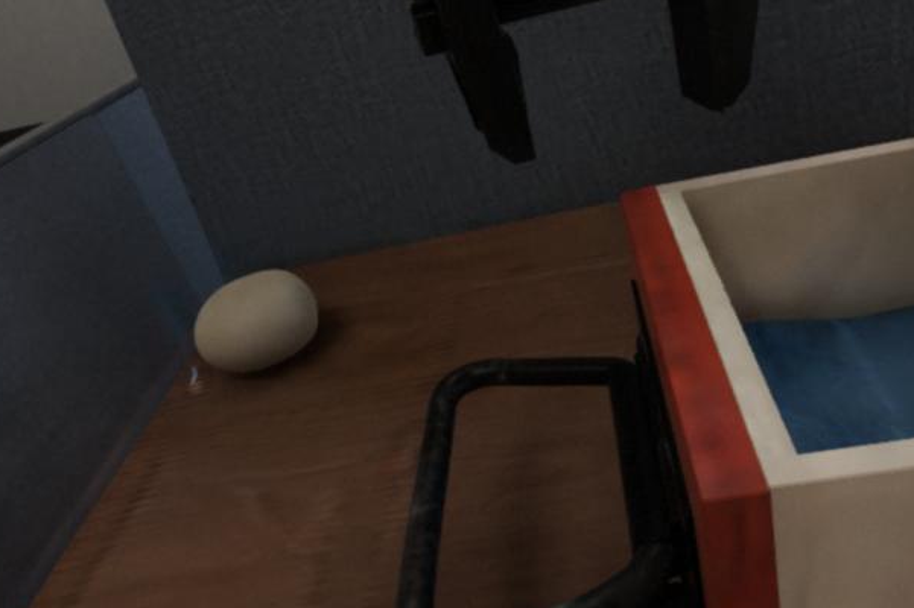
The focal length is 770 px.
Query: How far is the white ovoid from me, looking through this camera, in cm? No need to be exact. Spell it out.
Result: thirty-two centimetres
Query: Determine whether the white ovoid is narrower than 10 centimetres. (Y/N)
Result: Y
